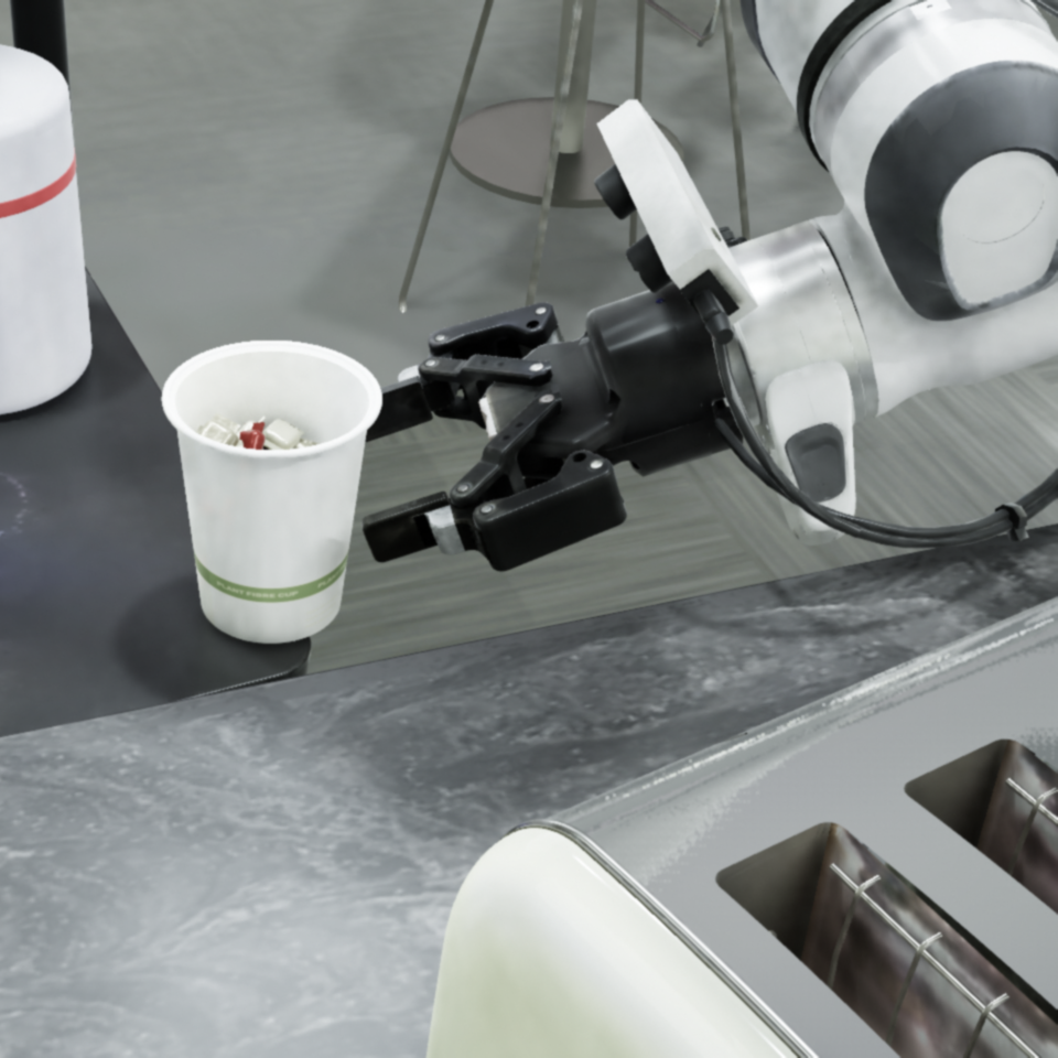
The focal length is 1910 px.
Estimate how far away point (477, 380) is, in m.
0.844
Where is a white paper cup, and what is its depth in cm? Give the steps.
Position in the image: (291, 456)
Edge pixels: (223, 631), (284, 340)
Span in the image = sqrt((284 - 223)^2 + (631 - 340)^2) = 297 px
True span: about 12.9 cm
Distance = focal length * true span / span in the image = 1910 * 12.9 / 297 = 83.0 cm
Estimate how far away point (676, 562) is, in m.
2.352
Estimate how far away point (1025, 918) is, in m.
0.370
